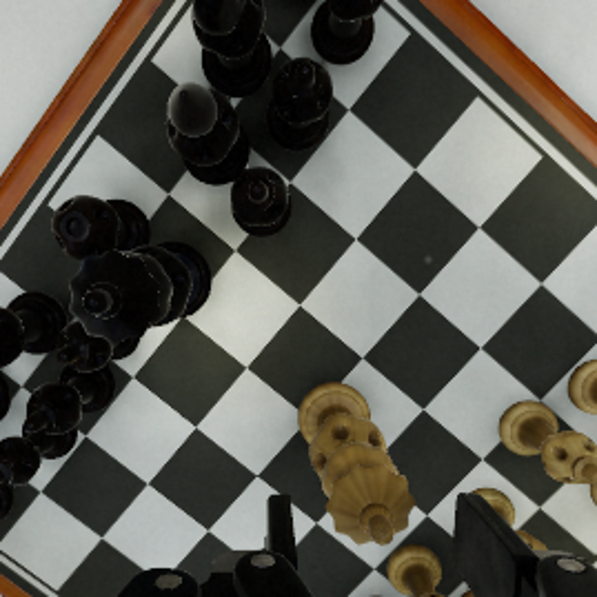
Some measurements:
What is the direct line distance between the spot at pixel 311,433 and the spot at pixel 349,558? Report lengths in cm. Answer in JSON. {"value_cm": 7.4}
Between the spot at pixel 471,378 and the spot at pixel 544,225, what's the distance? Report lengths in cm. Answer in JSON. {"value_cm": 7.7}
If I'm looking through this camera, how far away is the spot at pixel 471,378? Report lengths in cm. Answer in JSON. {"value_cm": 27.0}
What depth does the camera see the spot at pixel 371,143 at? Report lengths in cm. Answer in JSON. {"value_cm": 25.9}
